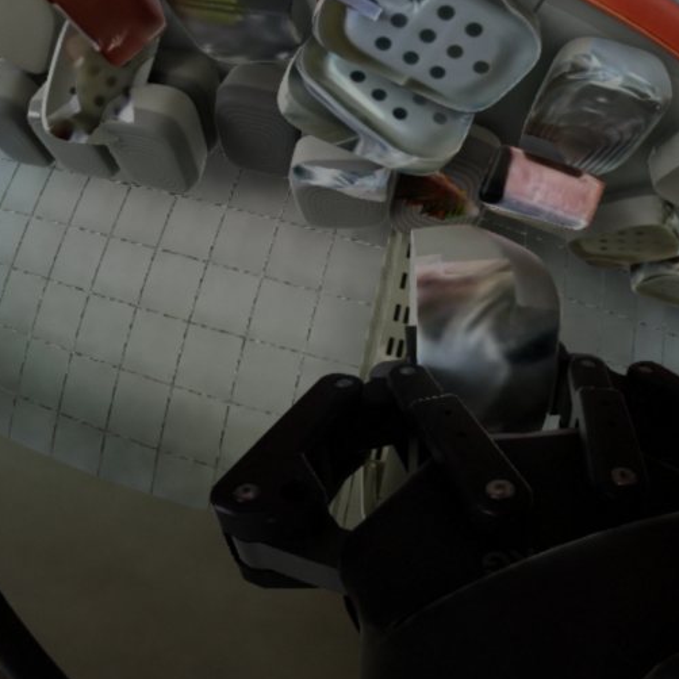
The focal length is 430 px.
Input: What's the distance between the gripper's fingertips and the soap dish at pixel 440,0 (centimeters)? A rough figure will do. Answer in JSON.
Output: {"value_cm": 19}
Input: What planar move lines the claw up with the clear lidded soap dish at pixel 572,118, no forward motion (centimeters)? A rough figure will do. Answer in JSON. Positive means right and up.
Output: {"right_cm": 9, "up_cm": 11}
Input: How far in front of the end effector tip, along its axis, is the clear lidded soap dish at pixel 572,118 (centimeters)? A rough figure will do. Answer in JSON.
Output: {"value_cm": 15}
